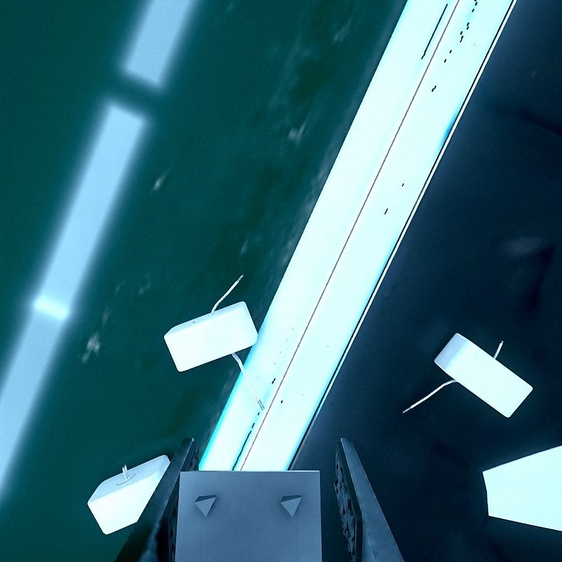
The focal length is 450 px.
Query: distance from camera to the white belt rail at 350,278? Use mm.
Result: roughly 217 mm
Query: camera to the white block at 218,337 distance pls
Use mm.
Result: roughly 202 mm
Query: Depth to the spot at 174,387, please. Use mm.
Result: roughly 227 mm
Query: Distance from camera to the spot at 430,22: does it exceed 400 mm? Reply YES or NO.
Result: NO
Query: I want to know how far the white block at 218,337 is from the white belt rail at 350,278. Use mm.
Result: roughly 69 mm
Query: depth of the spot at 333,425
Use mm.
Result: roughly 230 mm
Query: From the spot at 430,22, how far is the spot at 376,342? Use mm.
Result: roughly 149 mm
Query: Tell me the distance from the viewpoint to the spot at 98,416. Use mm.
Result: roughly 229 mm
